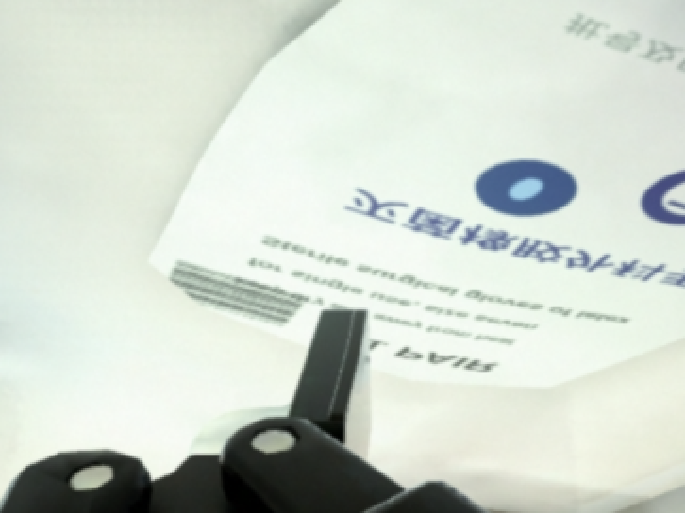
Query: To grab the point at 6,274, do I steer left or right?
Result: Left.
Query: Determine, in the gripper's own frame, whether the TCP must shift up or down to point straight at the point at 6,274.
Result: Down.
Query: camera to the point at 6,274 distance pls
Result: 25.1 cm.
